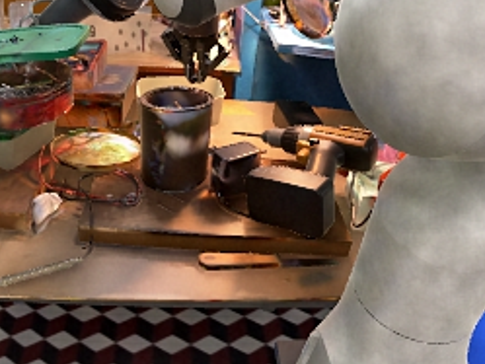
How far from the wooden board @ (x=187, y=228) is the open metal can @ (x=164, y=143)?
115 millimetres

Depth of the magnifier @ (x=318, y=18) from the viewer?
594 millimetres

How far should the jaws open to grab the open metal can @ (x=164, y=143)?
92 millimetres

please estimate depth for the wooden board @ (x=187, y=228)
566 millimetres

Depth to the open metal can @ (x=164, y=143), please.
575 millimetres

